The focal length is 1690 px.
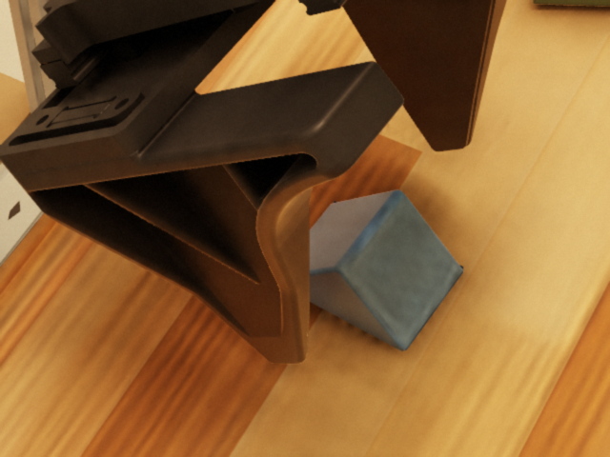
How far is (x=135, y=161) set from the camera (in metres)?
0.322

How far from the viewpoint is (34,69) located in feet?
2.989

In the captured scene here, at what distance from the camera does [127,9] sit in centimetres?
33.5

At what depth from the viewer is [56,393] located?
409 mm

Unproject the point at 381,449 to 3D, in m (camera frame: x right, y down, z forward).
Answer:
(0.018, 0.052, 0.400)

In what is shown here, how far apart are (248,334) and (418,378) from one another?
47mm

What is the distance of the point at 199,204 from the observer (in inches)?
14.06

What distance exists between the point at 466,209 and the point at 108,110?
0.137 meters

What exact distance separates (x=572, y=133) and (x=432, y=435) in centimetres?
10.2

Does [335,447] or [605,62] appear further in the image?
[605,62]

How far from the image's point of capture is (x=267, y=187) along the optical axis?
322 millimetres

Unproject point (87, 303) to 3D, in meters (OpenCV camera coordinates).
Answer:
(-0.055, 0.019, 0.424)

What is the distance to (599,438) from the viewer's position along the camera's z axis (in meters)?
0.402

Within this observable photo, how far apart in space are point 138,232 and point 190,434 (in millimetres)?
56

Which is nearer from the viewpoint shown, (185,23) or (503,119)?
(185,23)

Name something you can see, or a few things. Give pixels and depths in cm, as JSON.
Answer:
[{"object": "blue block", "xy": [381, 265], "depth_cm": 41.3}]

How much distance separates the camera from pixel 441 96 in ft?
1.383

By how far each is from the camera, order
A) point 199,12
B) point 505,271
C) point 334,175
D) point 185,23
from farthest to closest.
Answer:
point 505,271, point 185,23, point 199,12, point 334,175
